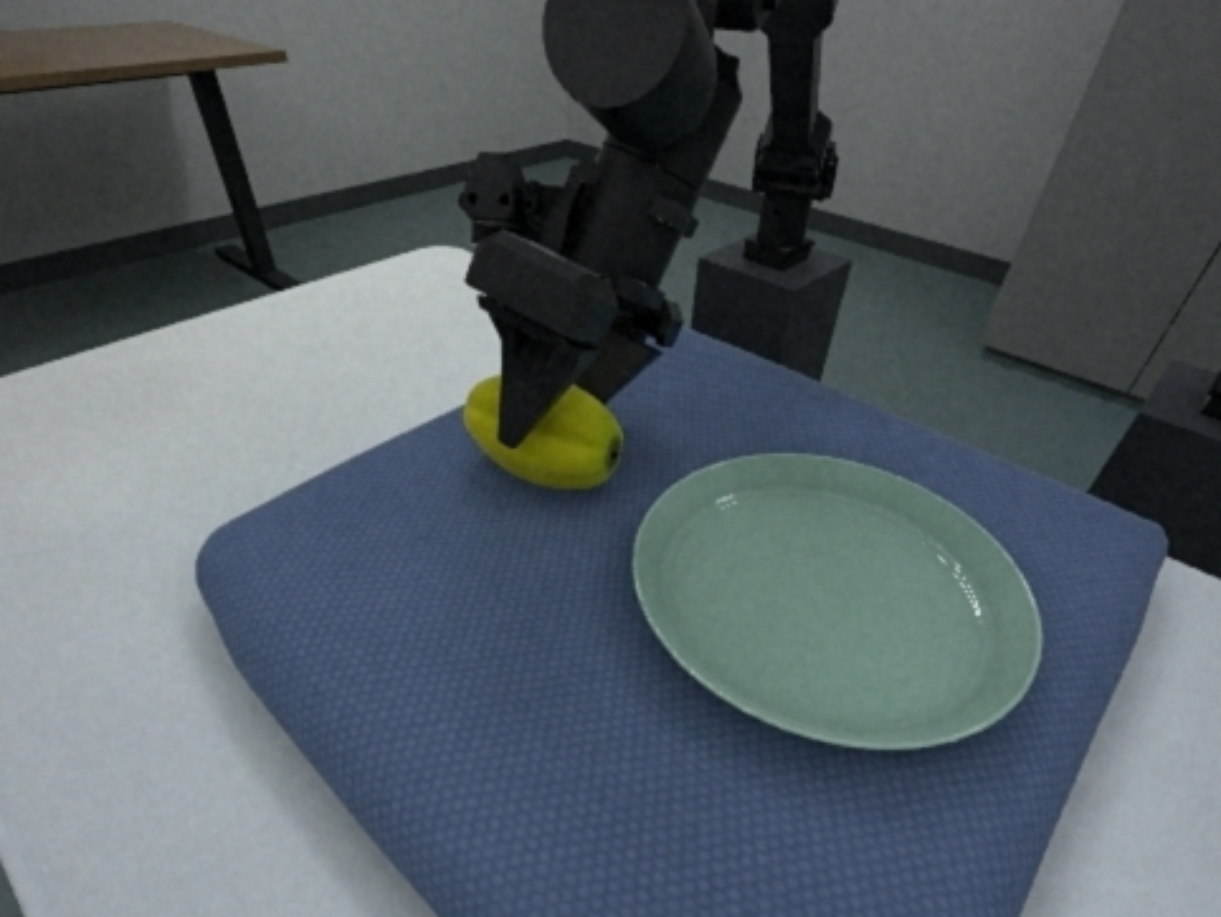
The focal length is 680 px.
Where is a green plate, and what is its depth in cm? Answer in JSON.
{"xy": [728, 573], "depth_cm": 36.4}
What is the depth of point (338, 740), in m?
0.30
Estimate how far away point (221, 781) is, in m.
0.33
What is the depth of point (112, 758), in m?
0.33
